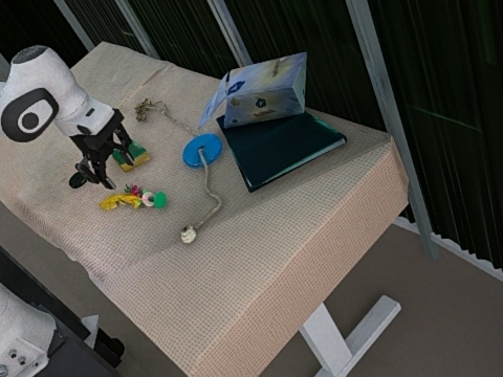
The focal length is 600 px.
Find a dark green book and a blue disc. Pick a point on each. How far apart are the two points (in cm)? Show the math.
Dark green book: at (247, 145), depth: about 139.7 cm
Blue disc: at (209, 152), depth: about 144.1 cm
Offset in the image plane: about 9.1 cm
Depth offset = 144.1 - 139.7 = 4.4 cm
Total distance = sqrt(offset in the image plane^2 + depth offset^2) = sqrt(9.1^2 + 4.4^2) = 10.1 cm
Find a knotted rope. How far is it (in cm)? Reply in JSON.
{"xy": [187, 238], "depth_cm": 127.6}
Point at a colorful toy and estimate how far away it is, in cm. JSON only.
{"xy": [134, 197], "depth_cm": 144.9}
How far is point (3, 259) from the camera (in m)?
1.678
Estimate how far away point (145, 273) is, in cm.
128.3
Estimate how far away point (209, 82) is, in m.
1.676
